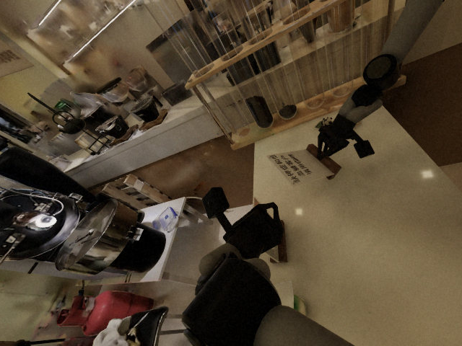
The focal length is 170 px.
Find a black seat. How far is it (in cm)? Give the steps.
Position in the image: (151, 321)
Edge pixels: (149, 310), (158, 343)
Span in the image = sqrt((158 - 149)^2 + (343 - 310)^2) = 34 px
True span: about 18.5 cm
Depth = focal length * true span / span in the image = 170 * 18.5 / 34 = 92.5 cm
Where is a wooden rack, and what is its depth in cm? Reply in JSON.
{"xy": [382, 21], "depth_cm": 60.4}
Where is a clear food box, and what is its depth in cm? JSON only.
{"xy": [166, 218], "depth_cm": 148.4}
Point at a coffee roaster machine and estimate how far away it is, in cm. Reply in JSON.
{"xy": [23, 233], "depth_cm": 97.9}
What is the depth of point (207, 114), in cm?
107.0
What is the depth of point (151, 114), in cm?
113.6
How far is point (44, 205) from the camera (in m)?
1.083
